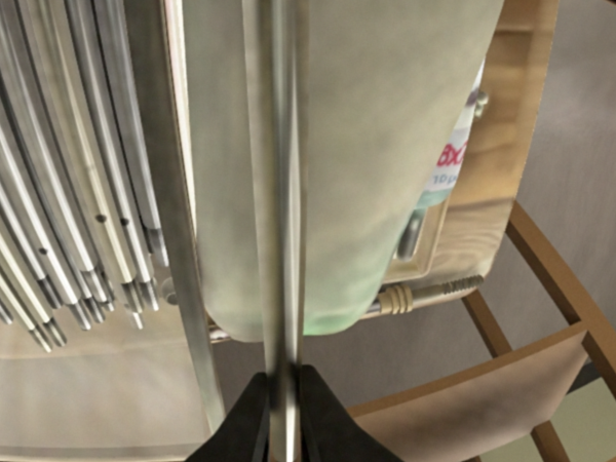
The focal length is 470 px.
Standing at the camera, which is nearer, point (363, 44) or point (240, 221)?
point (363, 44)

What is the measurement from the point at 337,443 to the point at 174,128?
5.7 cm

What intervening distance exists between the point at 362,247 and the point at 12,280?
0.121 m

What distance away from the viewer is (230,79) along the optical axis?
0.111 m

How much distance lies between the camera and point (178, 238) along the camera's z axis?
0.091 metres

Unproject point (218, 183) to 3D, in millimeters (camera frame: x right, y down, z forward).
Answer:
(-26, -14, 132)

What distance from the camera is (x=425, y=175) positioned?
0.507 feet

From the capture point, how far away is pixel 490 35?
126 mm

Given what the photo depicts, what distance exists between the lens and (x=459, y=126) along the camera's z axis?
0.508 feet

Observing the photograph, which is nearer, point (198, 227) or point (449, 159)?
point (198, 227)

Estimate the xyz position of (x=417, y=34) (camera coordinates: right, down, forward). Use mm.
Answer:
(29, -50, 113)

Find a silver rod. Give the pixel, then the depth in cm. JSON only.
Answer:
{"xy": [287, 54], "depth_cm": 5.2}

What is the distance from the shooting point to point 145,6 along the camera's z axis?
2.39 inches

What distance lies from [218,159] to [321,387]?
0.223ft

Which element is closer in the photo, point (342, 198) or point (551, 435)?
point (342, 198)

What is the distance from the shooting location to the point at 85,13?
91 millimetres

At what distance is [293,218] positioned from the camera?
0.069 meters

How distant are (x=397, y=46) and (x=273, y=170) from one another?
7.0 cm
